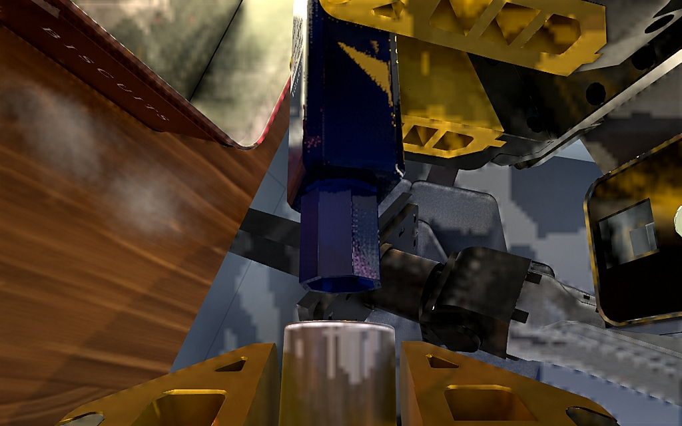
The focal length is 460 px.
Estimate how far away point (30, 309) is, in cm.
19.7
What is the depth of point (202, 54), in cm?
24.1
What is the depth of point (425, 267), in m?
0.432
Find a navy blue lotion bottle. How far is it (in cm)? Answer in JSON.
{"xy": [353, 167], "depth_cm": 8.7}
